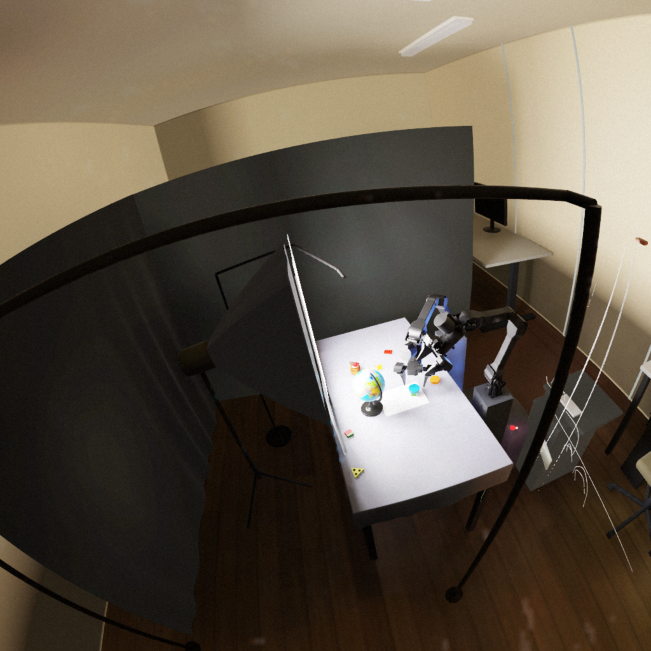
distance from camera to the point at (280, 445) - 8 ft
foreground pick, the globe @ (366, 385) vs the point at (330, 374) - The globe @ (366, 385)
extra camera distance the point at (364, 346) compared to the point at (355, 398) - 1 ft
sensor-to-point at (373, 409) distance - 5 ft
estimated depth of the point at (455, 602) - 4 ft
